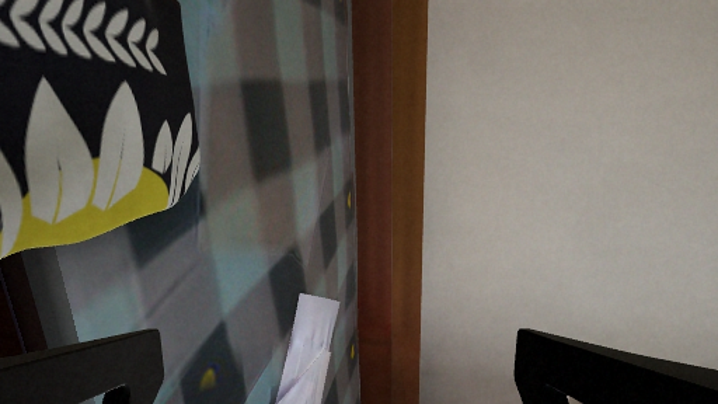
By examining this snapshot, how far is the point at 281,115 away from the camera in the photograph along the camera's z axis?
0.518m

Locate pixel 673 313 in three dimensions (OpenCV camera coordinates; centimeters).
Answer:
(87.5, 31.0, 111.4)

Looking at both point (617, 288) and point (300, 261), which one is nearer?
point (300, 261)

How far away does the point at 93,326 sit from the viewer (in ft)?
0.792

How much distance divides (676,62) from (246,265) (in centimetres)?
108.2

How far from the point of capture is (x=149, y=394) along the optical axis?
9.5cm

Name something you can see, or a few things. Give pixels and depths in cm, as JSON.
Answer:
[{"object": "white paper", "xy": [317, 328], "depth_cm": 68.3}]

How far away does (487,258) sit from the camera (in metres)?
1.167

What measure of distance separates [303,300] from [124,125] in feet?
1.389

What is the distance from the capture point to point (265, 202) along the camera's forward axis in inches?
19.13

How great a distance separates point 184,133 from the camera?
0.291 meters

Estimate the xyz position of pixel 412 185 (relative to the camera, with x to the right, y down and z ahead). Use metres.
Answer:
(0.151, -0.045, 1.119)

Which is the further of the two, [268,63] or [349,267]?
[349,267]

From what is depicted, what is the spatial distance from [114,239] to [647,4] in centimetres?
115.8

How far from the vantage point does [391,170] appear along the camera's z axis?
109.9 cm

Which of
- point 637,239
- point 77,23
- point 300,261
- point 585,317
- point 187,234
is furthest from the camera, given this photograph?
point 585,317

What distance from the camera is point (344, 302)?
38.34 inches

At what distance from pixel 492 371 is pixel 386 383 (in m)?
0.341
